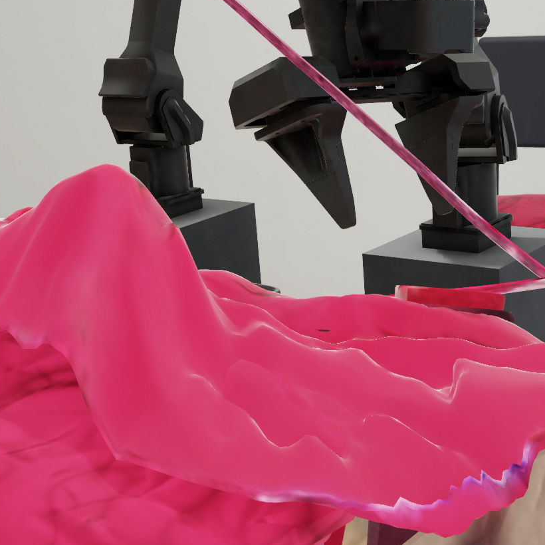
What is the depth value of the point at [260, 367] in centimeters?
=> 43.0
Report the depth value at the point at [218, 480]. Use centimeters.
=> 34.6
the point at [539, 283] further than 80 centimetres from cam
Return a boolean.
=> False
depth check: the point at [161, 123] beyond the point at [507, 128]? Return a boolean.
=> True
